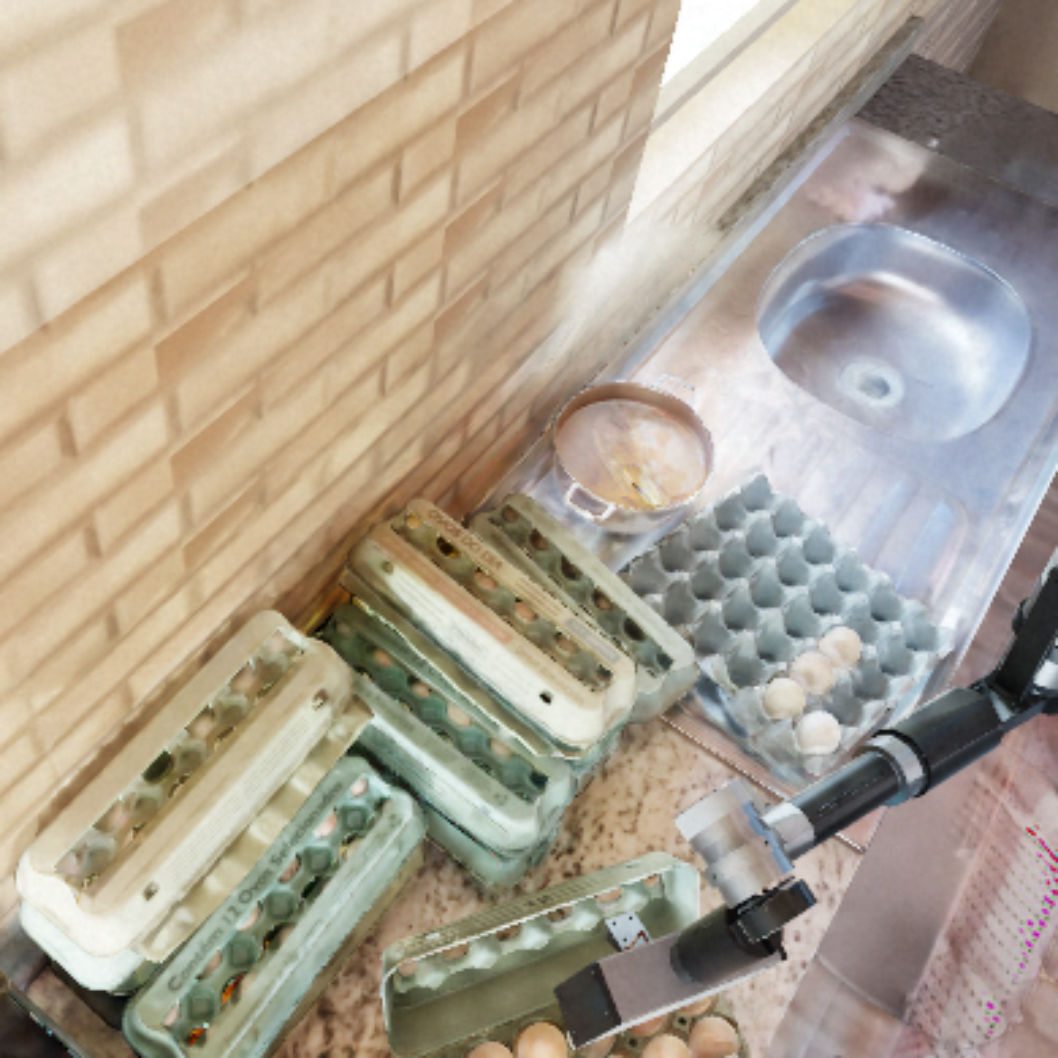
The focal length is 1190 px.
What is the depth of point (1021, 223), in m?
1.91
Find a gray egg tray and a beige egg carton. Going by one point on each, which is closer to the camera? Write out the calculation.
Gray egg tray: pixel (714, 565), depth: about 136.5 cm
Beige egg carton: pixel (511, 674), depth: about 107.5 cm
Compare the depths: 107.5 < 136.5
Answer: beige egg carton
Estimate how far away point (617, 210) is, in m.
1.33
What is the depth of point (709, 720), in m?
1.29
